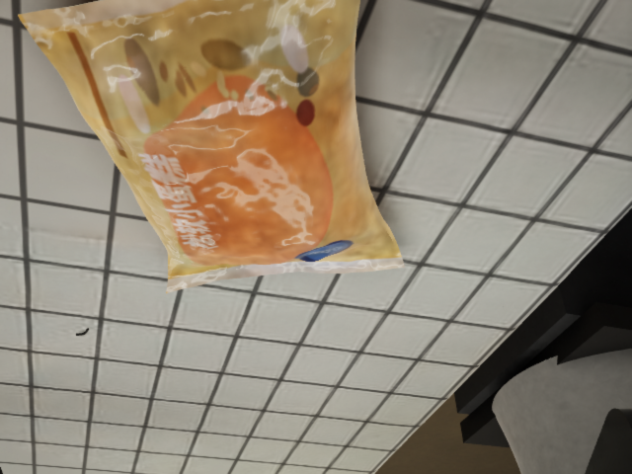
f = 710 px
the spot at pixel (2, 451) depth from viewpoint - 0.543 m.
more remote of the spot at pixel (490, 160) and the orange food packet seen at (276, 83) - The spot at pixel (490, 160).
the spot at pixel (247, 267) range from camera - 0.331 m.
distance from the spot at pixel (247, 267) to the orange food packet seen at (276, 83) - 0.123 m.
